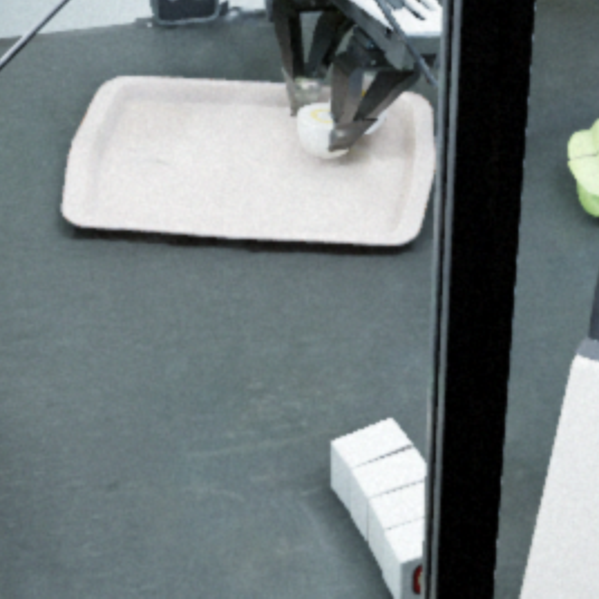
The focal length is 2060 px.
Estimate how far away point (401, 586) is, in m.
1.022
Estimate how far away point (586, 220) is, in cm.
126.2
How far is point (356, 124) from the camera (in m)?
1.260
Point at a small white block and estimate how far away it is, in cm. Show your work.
Position in the image: (376, 436)
Edges: (331, 486), (393, 422)
Span in the image = sqrt((393 - 331)^2 + (486 - 422)^2) = 89 px
True span ≈ 4.8 cm
Depth = focal length * true span / span in the image = 2060 * 4.8 / 89 = 111.1 cm
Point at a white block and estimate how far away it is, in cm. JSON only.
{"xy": [401, 512], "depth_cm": 103.2}
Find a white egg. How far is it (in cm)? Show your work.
Position in the image: (309, 135)
Edges: (309, 105), (327, 158)
Span in the image = sqrt((327 - 309)^2 + (158 - 105)^2) = 56 px
True span ≈ 3.7 cm
Depth = focal length * true span / span in the image = 2060 * 3.7 / 56 = 136.1 cm
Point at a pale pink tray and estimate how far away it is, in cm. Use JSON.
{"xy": [164, 144], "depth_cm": 131.0}
